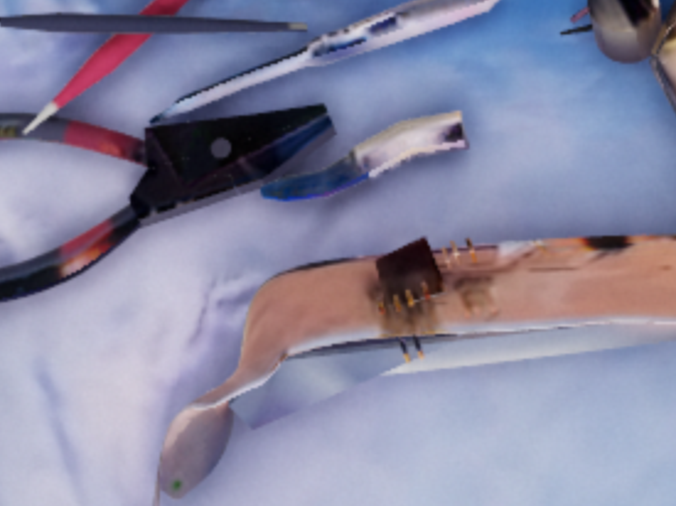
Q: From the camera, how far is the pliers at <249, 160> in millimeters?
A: 678 millimeters.
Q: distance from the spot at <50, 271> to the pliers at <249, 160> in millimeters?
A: 86 millimeters.
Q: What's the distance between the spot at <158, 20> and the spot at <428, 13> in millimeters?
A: 104 millimeters.
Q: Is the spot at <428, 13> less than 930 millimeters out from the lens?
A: Yes.
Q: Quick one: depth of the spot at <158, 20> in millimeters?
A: 691 millimeters.
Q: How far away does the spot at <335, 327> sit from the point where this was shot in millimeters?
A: 622 millimeters.
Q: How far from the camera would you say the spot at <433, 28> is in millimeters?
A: 687 millimeters.
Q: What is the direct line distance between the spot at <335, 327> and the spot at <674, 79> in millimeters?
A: 151 millimeters.
